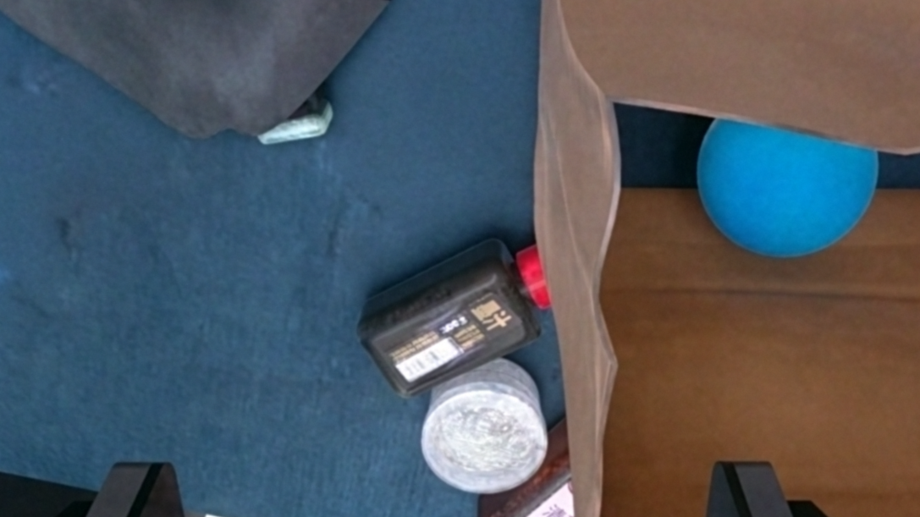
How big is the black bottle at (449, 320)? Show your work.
Actual size ≈ 7.5 cm
Opposite edges: (371, 359), (525, 283)
Apparent size = √((525 - 371)² + (359 - 283)²) = 172 px
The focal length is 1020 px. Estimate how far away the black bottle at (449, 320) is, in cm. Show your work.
Depth = focal length × actual size / apparent size = 1020 × 7.5 / 172 = 44.5 cm
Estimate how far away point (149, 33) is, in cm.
38.7
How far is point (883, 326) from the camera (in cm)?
33.4
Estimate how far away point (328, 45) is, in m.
0.39
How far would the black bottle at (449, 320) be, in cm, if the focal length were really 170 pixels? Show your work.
Depth = focal length × actual size / apparent size = 170 × 7.5 / 172 = 7.4 cm
